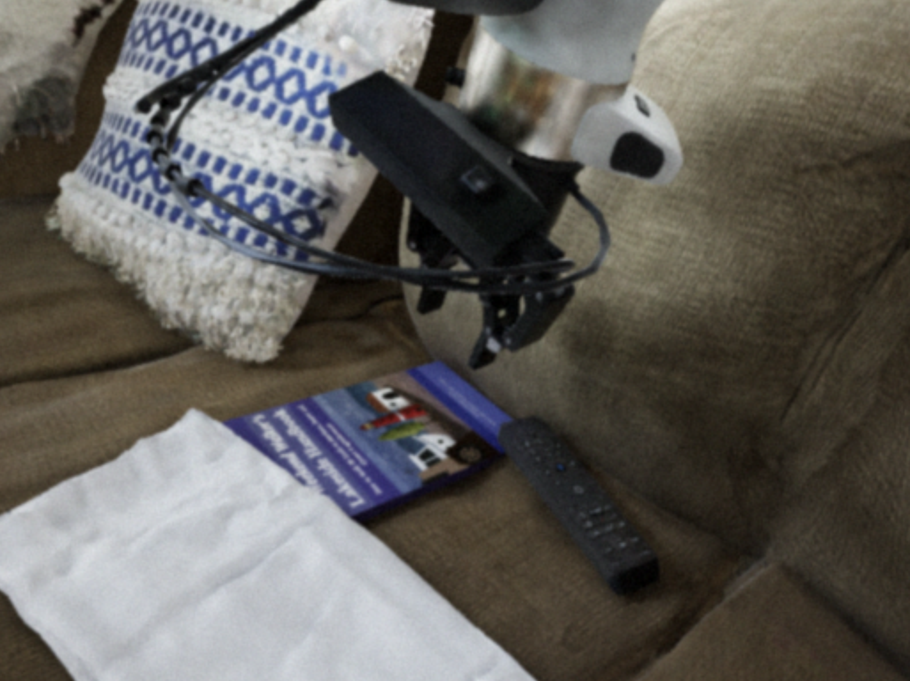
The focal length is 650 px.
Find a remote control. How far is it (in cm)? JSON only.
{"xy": [582, 511], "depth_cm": 51.4}
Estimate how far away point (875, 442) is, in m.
0.446
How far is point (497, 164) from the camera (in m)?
0.331
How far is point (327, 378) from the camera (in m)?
0.654
